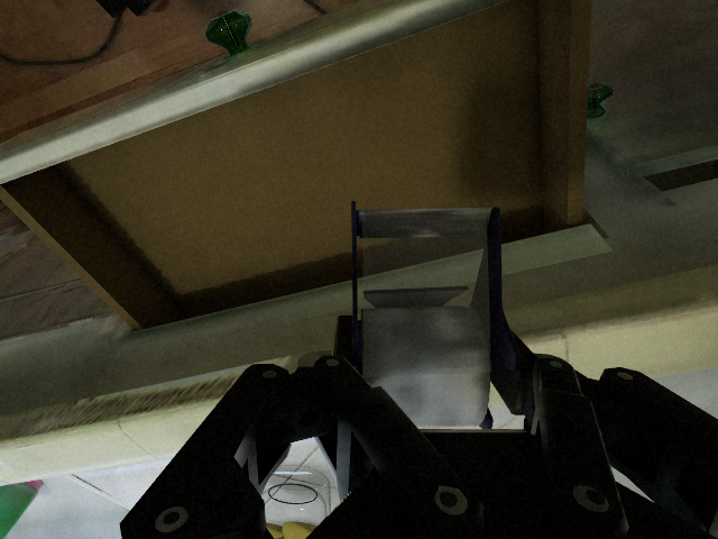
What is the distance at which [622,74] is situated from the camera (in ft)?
1.50

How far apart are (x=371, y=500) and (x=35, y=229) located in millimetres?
372

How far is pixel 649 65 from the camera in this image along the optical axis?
1.486 feet

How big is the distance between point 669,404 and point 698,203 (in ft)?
0.85

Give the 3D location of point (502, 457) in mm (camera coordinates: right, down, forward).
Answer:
(32, 43, 88)

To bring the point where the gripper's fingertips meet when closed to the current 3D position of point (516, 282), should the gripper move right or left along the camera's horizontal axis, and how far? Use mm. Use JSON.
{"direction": "right", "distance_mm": 90}

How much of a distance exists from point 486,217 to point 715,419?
8.9 cm

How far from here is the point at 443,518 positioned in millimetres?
66

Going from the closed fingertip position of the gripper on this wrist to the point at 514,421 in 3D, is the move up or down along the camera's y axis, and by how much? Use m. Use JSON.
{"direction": "down", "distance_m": 0.083}

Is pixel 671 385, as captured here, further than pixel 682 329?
Yes

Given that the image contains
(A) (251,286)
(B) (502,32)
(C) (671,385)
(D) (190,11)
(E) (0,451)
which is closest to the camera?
(C) (671,385)

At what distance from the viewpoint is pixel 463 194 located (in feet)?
1.17

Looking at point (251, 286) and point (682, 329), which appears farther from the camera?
point (251, 286)

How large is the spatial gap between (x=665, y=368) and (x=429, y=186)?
8.52 inches

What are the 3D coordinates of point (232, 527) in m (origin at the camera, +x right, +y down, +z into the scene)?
(-0.022, 0.044, 0.067)

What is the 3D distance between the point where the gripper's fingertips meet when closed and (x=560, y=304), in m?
0.12

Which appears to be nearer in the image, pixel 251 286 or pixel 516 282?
pixel 516 282

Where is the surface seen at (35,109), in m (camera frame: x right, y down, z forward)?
(-0.860, -0.425, 1.033)

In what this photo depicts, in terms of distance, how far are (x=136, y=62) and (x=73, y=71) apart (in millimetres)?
167

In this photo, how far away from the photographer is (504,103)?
306 mm

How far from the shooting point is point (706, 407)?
10.59 inches

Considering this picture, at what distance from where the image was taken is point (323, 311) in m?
0.32

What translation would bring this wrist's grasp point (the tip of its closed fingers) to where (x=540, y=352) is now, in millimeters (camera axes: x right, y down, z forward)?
(81, 20, 55)

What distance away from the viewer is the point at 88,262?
35.3 cm

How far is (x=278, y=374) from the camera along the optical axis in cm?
11.2

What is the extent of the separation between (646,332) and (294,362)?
214 millimetres

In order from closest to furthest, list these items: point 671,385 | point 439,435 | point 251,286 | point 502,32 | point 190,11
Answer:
1. point 439,435
2. point 671,385
3. point 502,32
4. point 251,286
5. point 190,11
